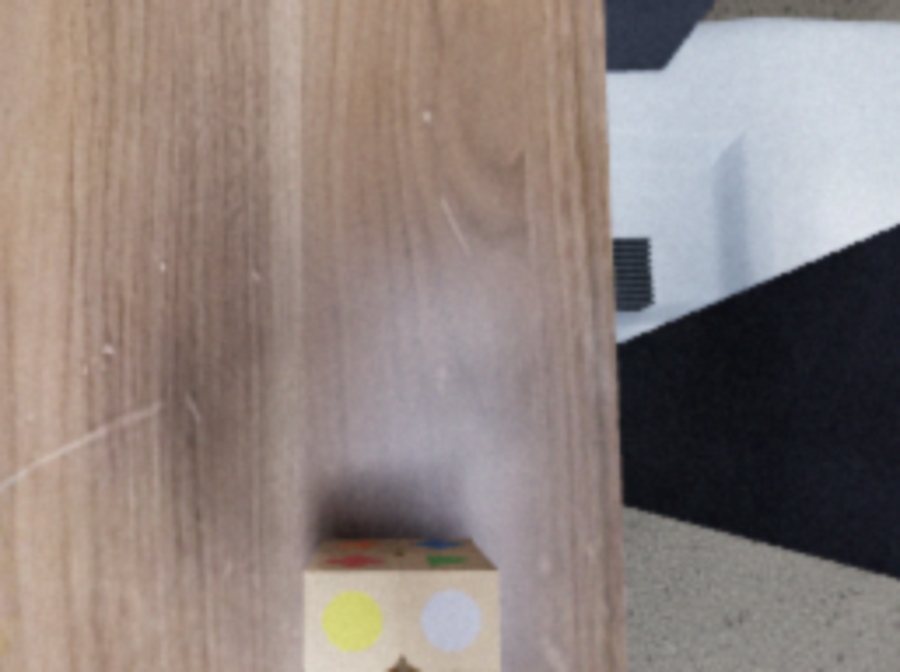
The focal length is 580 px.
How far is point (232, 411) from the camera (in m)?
0.198
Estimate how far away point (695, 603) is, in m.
1.035
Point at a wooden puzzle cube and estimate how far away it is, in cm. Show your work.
Position in the image: (425, 631)
Edges: (305, 656), (500, 656)
Span in pixels = 500 - 305 = 195 px
Actual span ≈ 4.9 cm
Depth = focal length · actual span / span in pixels = 580 · 4.9 / 195 = 14.6 cm
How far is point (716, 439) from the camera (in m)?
0.359
